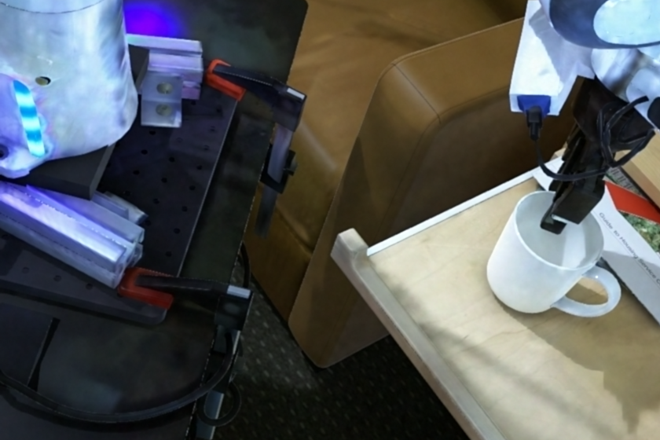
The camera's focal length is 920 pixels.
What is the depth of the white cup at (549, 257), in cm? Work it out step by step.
True size ~ 12.3 cm
Edges: (502, 234), (620, 293)
Apparent size = sqrt((620 - 502)**2 + (293 - 234)**2) = 132 px
Distance = focal length * true size / apparent size = 920 * 12.3 / 132 = 85.7 cm
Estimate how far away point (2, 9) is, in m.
0.632
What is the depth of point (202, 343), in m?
0.755
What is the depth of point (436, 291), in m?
0.907
